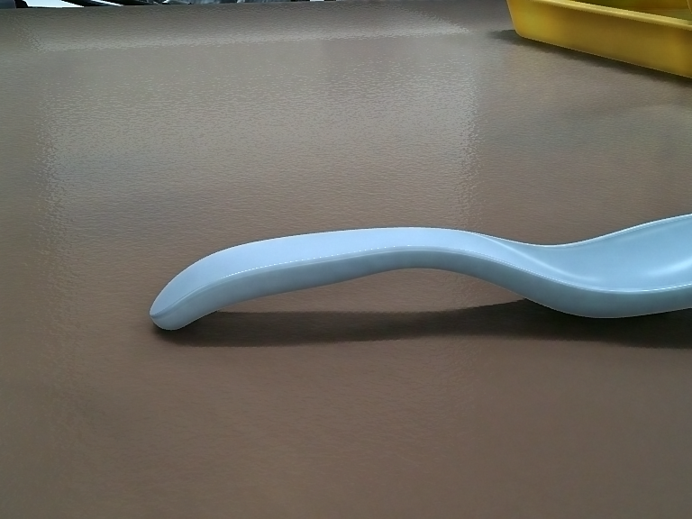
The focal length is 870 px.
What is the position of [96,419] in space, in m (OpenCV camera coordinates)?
(-0.045, 0.029, 0.158)

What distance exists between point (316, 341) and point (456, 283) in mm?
47

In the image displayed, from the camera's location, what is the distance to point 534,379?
0.175m

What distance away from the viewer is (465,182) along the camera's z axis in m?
0.293

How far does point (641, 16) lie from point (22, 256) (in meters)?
0.360

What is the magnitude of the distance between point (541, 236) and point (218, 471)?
13.6cm

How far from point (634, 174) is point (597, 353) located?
0.140 meters

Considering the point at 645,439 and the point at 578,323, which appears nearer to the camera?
the point at 645,439

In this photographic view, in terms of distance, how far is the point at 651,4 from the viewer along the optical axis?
491 millimetres

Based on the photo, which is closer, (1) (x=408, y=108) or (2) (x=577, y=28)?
(1) (x=408, y=108)

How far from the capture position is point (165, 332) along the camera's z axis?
19.0 centimetres

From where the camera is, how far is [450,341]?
189 mm

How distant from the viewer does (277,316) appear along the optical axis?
198 mm

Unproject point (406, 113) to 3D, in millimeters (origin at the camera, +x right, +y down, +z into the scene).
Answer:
(27, -64, 381)

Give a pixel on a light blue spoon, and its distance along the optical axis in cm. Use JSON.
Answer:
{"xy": [582, 268], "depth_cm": 20.9}

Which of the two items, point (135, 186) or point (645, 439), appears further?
point (135, 186)

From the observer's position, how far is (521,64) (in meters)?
0.499

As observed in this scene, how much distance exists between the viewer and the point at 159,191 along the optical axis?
0.906ft
